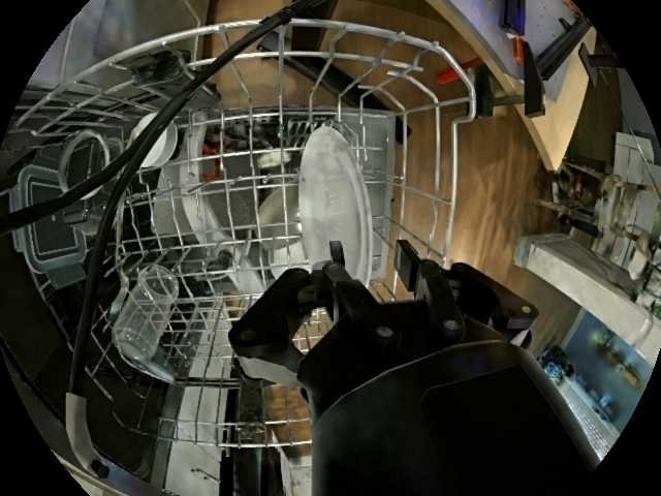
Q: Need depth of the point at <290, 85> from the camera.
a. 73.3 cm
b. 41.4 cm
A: a
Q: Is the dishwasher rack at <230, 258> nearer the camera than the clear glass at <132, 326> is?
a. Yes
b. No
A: b
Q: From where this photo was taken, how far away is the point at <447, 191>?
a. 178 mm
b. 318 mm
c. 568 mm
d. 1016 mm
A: d
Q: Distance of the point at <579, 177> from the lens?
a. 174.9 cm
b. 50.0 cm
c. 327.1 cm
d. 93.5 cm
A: d
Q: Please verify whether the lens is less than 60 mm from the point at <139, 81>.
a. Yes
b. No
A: b
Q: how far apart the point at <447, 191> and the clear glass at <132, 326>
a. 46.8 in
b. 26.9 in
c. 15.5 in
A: a
